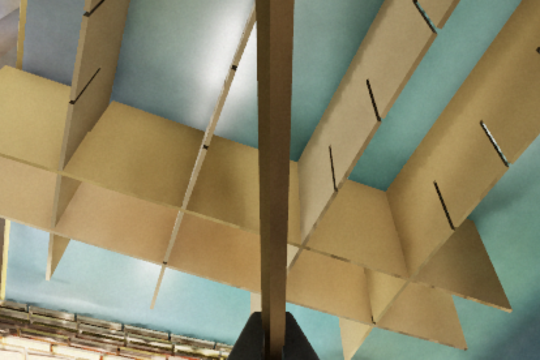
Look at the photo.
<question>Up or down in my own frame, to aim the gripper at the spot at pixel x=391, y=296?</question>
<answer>down</answer>
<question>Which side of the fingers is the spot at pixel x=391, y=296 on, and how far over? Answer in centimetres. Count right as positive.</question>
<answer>9.4</answer>
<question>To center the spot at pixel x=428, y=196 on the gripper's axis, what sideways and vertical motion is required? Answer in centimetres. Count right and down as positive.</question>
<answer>[12.0, 7.1]</answer>
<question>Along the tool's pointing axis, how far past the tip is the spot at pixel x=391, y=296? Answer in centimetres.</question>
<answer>19.1</answer>
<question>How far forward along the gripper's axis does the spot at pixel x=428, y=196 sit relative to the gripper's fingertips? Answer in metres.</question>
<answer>0.214</answer>
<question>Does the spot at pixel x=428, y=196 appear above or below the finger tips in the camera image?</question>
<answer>above</answer>
